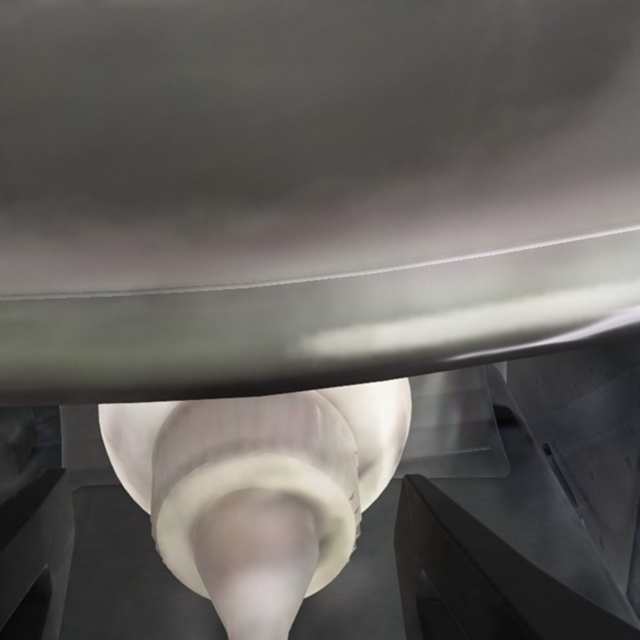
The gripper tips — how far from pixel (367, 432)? 2.4 cm
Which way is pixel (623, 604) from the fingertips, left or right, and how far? Right: 9.1 cm
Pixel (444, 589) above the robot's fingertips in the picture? Nope
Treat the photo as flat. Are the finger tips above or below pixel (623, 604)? Above
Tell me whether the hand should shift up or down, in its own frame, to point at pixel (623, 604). Down
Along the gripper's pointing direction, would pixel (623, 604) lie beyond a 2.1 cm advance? Yep
